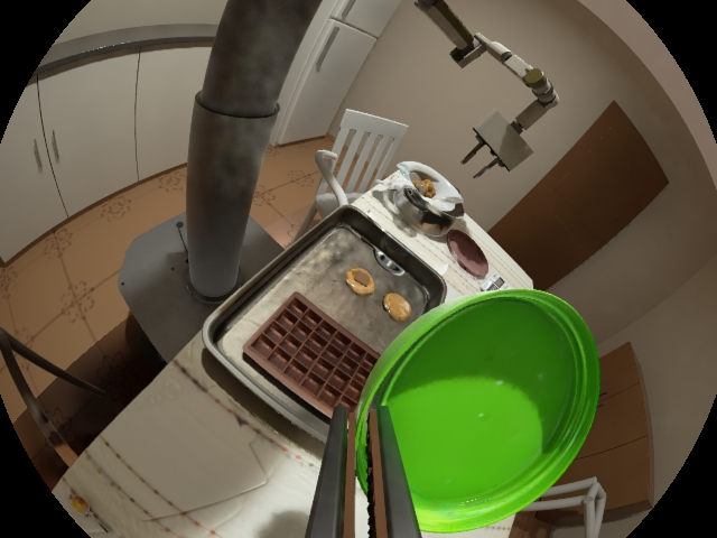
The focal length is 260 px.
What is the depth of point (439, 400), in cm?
8.5
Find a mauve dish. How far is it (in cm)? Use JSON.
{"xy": [474, 267], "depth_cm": 76.4}
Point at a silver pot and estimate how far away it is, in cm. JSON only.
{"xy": [404, 189], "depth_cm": 63.7}
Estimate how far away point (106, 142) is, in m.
0.756
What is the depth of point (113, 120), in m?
0.710
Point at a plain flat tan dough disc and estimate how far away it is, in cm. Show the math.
Location: (392, 307)
Opposite edges: (386, 295), (408, 318)
Span in pixels = sqrt((408 - 386)^2 + (318 - 295)^2) = 32 px
Real span ≈ 6.3 cm
Depth = focal length * real span / span in pixels = 260 * 6.3 / 32 = 51.2 cm
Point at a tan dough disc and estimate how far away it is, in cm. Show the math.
Location: (359, 284)
Opposite edges: (349, 270), (371, 292)
Span in pixels = sqrt((371 - 349)^2 + (292 - 270)^2) = 31 px
Real span ≈ 6.1 cm
Depth = focal length * real span / span in pixels = 260 * 6.1 / 31 = 51.2 cm
